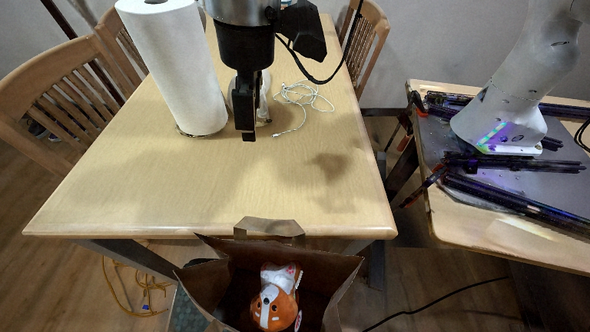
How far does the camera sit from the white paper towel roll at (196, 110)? 520 millimeters or so.
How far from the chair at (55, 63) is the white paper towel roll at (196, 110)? Around 560 millimeters, point to point.
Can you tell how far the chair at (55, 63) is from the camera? 667 millimeters from the camera.
